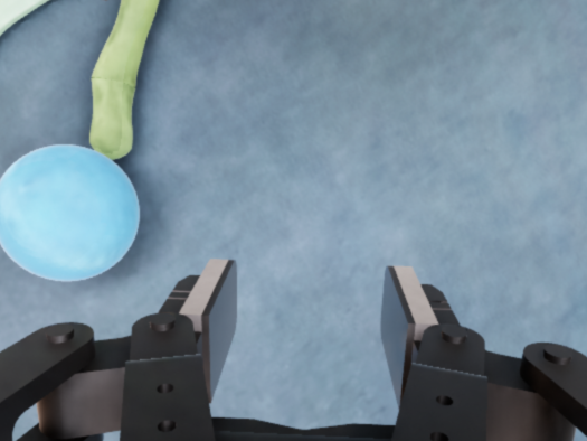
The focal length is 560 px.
<question>Find the difference in distance from the camera, the spot at pixel <573, 93> versus the blue ball at <75, 198>.</question>
<answer>Seen from the camera, the spot at pixel <573, 93> lies further off than the blue ball at <75, 198> by about 0.050 m.</answer>
<question>What is the distance between the camera and the spot at pixel <541, 146>?</question>
<answer>Along the camera's viewing axis, the spot at pixel <541, 146> is 0.285 m out.</answer>
<question>How distant is the spot at pixel <167, 205> from the blue ball at <75, 198>?</question>
<answer>The estimated distance from the spot at pixel <167, 205> to the blue ball at <75, 198> is 0.063 m.</answer>
<question>Could you check if the spot at pixel <167, 205> is closer to the camera than 0.1 m?</question>
<answer>nope</answer>
